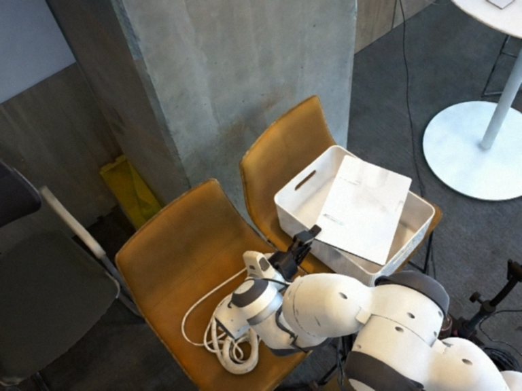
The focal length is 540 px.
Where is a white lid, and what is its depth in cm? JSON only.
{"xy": [368, 233], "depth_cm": 138.5}
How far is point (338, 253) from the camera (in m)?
1.473
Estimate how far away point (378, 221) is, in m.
1.408
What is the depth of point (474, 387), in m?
0.779
